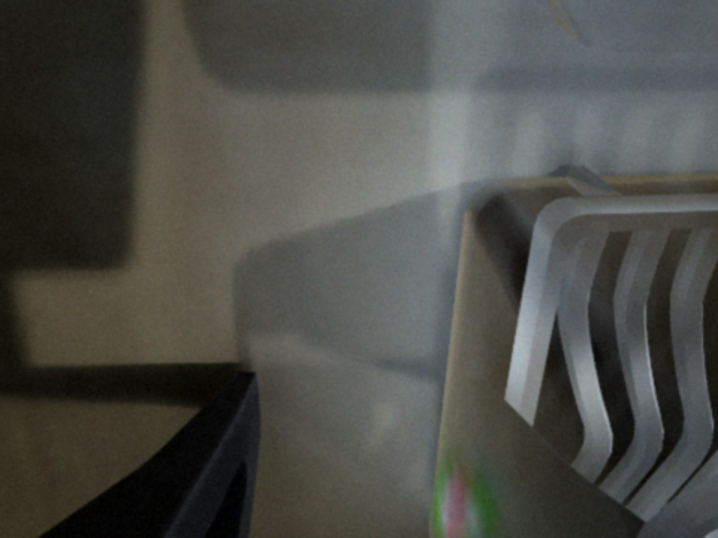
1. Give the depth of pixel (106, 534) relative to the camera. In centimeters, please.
Approximately 6.4 centimeters.
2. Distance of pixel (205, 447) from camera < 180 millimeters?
yes
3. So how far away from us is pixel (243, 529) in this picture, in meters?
The depth is 0.102 meters.
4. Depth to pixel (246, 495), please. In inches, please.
It's roughly 4.1 inches from the lens.
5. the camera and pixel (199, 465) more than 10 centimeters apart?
no
